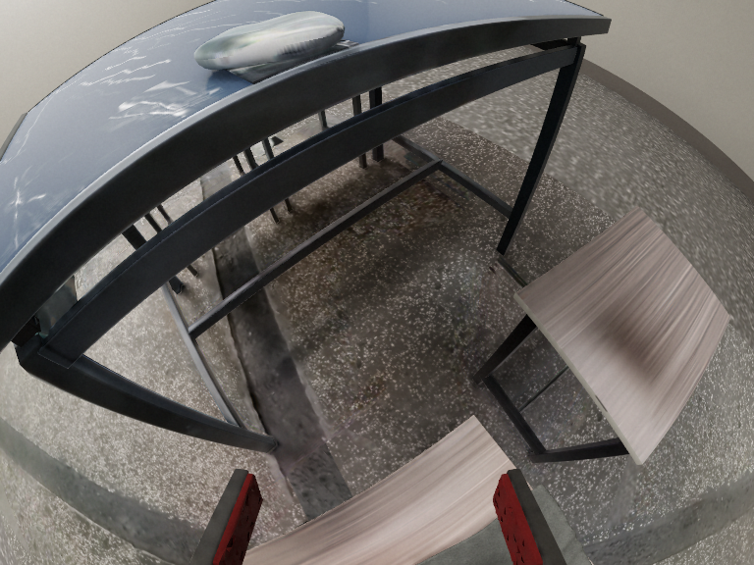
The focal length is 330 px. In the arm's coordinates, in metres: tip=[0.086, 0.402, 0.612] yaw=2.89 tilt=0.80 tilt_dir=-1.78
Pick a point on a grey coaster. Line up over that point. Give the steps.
Grey coaster: pixel (261, 75)
Spot straight below the gripper: (388, 465)
Gap right in the picture ≈ -0.073 m
Gap up in the picture ≈ 0.216 m
Picture right, in the arm's axes = (cos(yaw), sin(yaw)) = (cos(2.89), sin(2.89)) = (-0.969, 0.249)
Picture up, in the arm's axes = (-sin(yaw), cos(yaw)) = (-0.249, -0.969)
Move = gap right · picture right + gap up · picture up = -0.073 · (-0.969, 0.249) + 0.216 · (-0.249, -0.969) = (0.017, -0.227) m
Goal = tip + move = (0.086, 0.402) + (0.017, -0.227) = (0.103, 0.175) m
Length of the move = √(0.017² + (-0.227)²) = 0.228 m
Lined up before the move (within 0.02 m)? 0.228 ≥ 0.02, so no
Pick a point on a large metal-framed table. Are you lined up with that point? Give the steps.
Large metal-framed table: pixel (100, 174)
Spot straight below the gripper: (388, 465)
Gap right in the picture ≈ -0.164 m
Gap up in the picture ≈ 0.142 m
Picture right, in the arm's axes = (cos(yaw), sin(yaw)) = (cos(2.89), sin(2.89)) = (-0.969, 0.249)
Picture up, in the arm's axes = (-sin(yaw), cos(yaw)) = (-0.249, -0.969)
Move = gap right · picture right + gap up · picture up = -0.164 · (-0.969, 0.249) + 0.142 · (-0.249, -0.969) = (0.124, -0.178) m
Goal = tip + move = (0.086, 0.402) + (0.124, -0.178) = (0.210, 0.224) m
Length of the move = √(0.124² + (-0.178)²) = 0.217 m
Lined up (within 0.02 m)? 0.217 ≥ 0.02, so no
